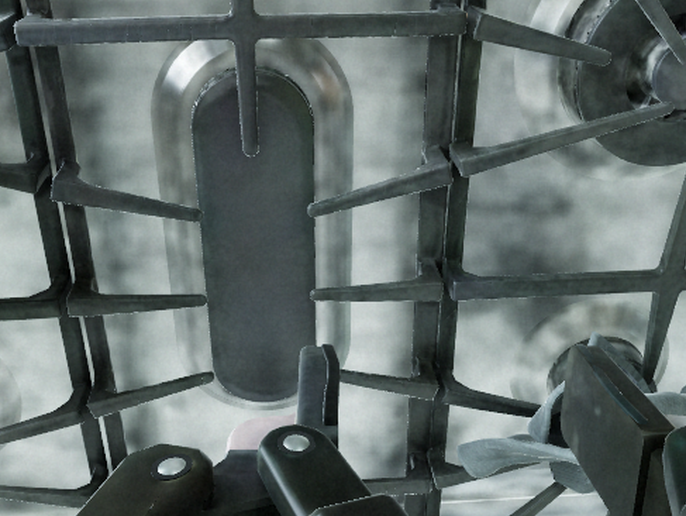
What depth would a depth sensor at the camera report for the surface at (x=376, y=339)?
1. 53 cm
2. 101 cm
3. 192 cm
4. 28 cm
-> 1.
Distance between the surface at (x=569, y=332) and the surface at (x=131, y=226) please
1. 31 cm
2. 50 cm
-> 1.
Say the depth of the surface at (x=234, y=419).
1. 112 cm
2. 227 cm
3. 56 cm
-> 3.
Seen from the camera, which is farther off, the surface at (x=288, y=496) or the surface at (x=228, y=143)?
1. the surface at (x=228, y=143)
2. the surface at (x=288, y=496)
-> 1.
